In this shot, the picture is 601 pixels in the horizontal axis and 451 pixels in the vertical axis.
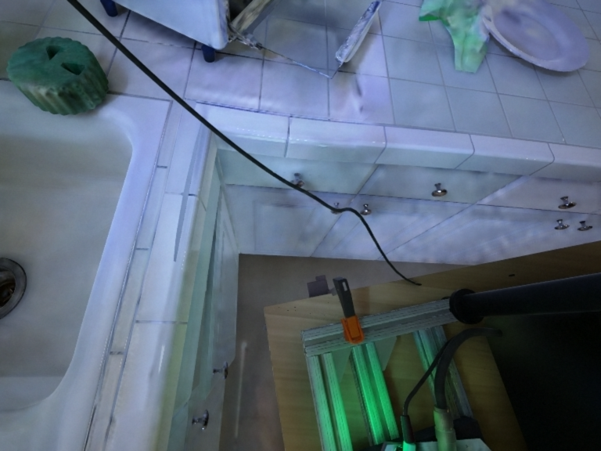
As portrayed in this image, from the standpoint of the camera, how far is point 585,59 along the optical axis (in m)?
0.559

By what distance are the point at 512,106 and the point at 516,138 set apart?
0.079 meters

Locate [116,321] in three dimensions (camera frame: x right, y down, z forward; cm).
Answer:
(-19.7, 10.2, 28.6)

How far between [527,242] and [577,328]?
767mm

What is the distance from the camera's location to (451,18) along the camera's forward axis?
1.831 feet

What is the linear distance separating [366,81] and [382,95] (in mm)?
38

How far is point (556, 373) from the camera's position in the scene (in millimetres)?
380

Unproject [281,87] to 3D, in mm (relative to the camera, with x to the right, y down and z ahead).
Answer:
(-31, -225, 437)

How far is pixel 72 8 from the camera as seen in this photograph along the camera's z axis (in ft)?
1.410

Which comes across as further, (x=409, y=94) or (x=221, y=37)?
(x=409, y=94)

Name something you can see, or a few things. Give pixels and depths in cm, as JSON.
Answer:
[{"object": "green cloth", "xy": [468, 29], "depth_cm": 54.7}, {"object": "green ridged disc", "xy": [41, 70], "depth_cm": 33.0}, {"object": "white plate", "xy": [550, 42], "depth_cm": 59.7}, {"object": "cabinet door", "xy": [447, 239], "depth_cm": 92.4}]

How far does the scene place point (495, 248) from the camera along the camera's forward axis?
102.4 centimetres

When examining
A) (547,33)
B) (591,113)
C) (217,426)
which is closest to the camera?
(591,113)

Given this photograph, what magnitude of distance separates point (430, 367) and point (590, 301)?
20.9 cm

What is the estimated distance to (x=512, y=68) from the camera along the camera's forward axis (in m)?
0.549

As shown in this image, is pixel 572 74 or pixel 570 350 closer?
pixel 570 350

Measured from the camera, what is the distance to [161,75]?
0.409 meters

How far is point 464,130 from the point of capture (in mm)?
465
